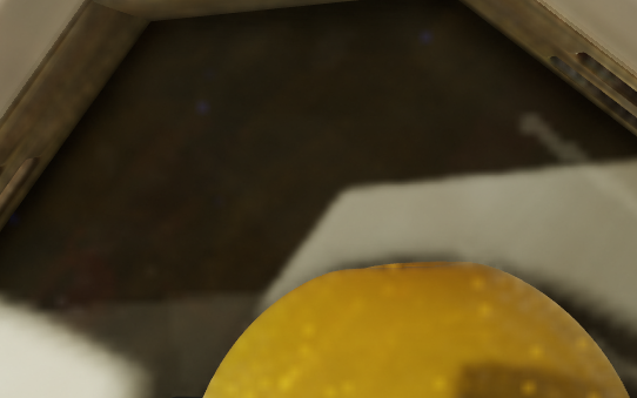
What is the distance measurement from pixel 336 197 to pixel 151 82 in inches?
1.33

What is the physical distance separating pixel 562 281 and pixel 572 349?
0.055m

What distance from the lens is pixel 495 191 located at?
0.638ft

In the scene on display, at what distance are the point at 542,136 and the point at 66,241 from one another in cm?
7.6

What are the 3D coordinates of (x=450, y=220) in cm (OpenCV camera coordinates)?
(2.1, 0.3, 19.5)

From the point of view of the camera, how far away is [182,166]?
0.639 ft

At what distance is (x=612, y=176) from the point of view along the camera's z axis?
0.636 ft

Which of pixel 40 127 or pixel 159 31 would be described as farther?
pixel 159 31

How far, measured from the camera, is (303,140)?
0.637 ft

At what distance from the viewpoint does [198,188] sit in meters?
0.195

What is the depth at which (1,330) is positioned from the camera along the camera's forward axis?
0.648 ft

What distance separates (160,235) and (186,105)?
0.021m

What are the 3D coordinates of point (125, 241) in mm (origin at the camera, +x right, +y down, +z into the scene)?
(-30, 7, 196)

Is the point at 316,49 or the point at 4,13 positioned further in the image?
the point at 316,49

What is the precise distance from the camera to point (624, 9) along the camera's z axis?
144 mm

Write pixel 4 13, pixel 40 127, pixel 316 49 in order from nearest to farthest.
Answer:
pixel 4 13 → pixel 40 127 → pixel 316 49

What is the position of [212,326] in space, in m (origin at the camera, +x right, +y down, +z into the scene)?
(-0.017, 0.020, 0.197)

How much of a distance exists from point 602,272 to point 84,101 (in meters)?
0.084

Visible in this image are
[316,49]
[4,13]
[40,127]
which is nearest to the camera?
[4,13]

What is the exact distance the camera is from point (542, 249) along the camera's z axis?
19.5 cm

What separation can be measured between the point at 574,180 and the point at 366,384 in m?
0.075

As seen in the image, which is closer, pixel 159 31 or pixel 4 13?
pixel 4 13

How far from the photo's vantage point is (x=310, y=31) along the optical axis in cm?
19.3
